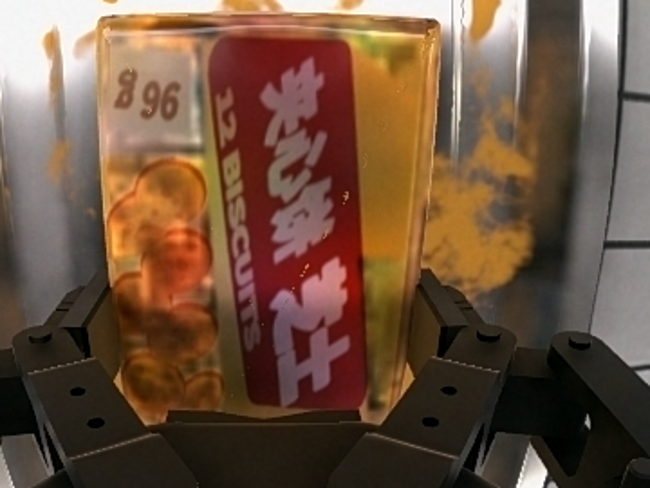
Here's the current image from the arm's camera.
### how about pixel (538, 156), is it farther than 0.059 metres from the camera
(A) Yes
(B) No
A

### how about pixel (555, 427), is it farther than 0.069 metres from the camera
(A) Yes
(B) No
A

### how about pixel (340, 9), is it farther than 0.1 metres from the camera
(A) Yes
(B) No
A

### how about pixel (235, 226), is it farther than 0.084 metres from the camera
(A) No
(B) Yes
B

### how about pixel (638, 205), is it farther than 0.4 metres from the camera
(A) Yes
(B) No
B

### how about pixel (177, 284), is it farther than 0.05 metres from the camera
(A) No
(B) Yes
B

